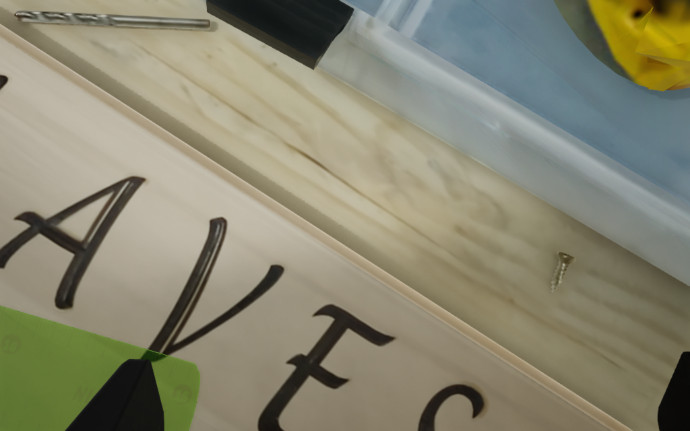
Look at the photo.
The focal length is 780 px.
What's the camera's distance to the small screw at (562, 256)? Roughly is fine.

10 inches

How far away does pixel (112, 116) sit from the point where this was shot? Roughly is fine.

9 inches

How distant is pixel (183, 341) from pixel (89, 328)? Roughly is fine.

1 inch

